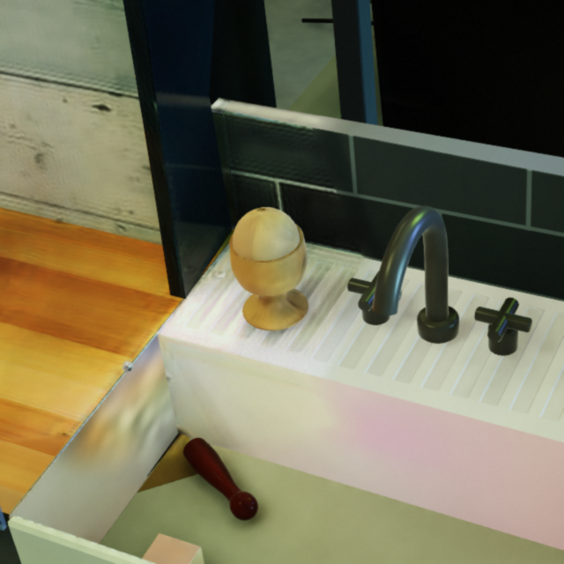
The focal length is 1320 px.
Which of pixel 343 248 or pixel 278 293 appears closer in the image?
pixel 278 293

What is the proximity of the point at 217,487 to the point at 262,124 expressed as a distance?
236 mm

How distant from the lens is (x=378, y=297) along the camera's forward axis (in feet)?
2.345

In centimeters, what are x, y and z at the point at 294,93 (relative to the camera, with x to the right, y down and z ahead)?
(2.0, -30.1, 211.1)

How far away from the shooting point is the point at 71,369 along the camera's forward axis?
0.828 m

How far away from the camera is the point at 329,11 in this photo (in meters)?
2.316

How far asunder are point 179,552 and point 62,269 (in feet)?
0.757

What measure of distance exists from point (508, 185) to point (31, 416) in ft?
1.053

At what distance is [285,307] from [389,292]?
0.455ft

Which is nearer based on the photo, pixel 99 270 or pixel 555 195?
pixel 555 195

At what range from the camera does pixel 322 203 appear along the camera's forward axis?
2.868 ft

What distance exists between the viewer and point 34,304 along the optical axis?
2.898ft

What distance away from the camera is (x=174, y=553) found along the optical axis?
2.565 ft

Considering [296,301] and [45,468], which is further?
[296,301]

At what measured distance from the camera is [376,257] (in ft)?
2.894

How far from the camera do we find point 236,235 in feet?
2.646

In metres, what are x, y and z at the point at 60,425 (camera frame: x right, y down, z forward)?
(-0.133, 0.086, 0.790)
